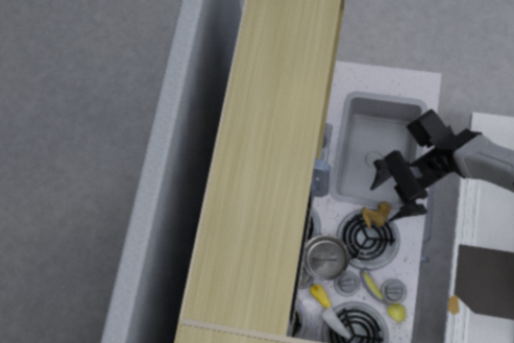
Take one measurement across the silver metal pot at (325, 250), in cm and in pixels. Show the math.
True span ≈ 9.6 cm
Opposite edges: (321, 280), (337, 237)
Apparent span = √((337 − 321)² + (280 − 237)²) = 46 px
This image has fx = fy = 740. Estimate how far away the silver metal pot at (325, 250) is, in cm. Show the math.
Depth = focal length × true span / apparent span = 740 × 9.6 / 46 = 154.4 cm
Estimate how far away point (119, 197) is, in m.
2.294
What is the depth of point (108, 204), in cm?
229.0
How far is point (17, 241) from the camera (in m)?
2.282
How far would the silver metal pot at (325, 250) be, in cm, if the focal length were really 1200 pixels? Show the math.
Depth = focal length × true span / apparent span = 1200 × 9.6 / 46 = 250.4 cm
